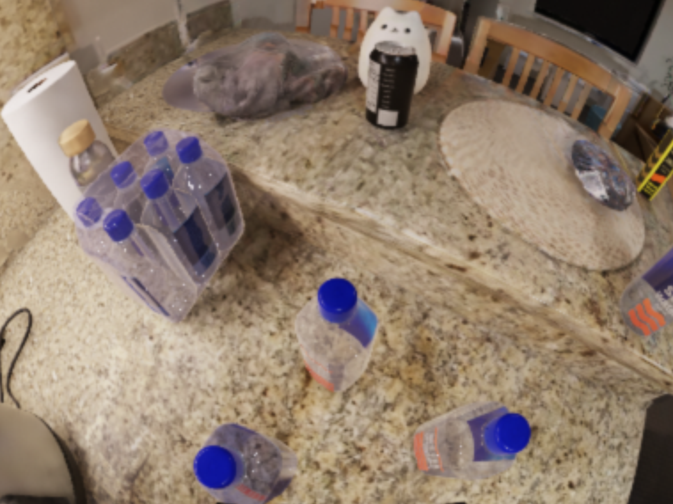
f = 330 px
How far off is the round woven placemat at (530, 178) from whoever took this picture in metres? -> I'd say 0.408 meters.
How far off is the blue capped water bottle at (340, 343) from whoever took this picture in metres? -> I'd say 0.253 meters.
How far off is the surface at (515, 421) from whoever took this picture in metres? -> I'd say 0.177 meters.
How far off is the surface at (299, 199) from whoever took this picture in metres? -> I'd say 0.395 meters.
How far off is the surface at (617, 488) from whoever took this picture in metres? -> I'd say 0.254 meters.
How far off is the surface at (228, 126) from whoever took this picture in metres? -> I'd say 0.468 meters.
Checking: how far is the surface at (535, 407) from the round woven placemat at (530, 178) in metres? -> Somewhere around 0.313 meters.
